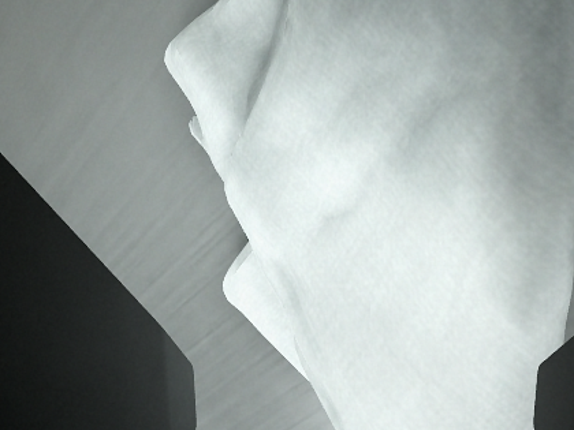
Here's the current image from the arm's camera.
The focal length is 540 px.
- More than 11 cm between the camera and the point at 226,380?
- Yes.
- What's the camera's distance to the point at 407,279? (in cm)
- Roughly 11.5 cm.
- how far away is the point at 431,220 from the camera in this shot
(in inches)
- Roughly 4.5 in.
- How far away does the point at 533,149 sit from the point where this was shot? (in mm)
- Roughly 108 mm.
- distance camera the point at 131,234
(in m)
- Roughly 0.251 m.
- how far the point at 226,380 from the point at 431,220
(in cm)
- Roughly 15.5 cm.
